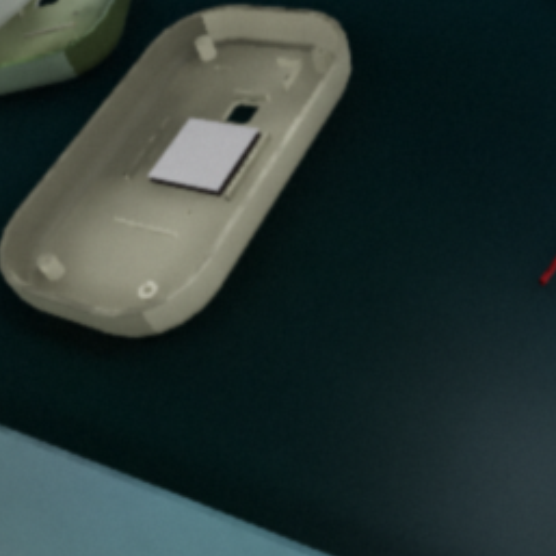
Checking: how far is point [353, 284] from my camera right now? 148 millimeters
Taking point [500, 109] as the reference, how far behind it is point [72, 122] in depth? 42 millimeters
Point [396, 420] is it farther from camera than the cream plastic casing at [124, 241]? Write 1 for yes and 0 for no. 0
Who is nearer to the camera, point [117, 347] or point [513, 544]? point [513, 544]
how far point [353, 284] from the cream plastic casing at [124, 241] 56 millimeters
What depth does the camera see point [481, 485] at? 117 millimeters
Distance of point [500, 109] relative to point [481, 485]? 89 millimeters
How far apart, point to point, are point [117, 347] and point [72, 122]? 83 millimeters
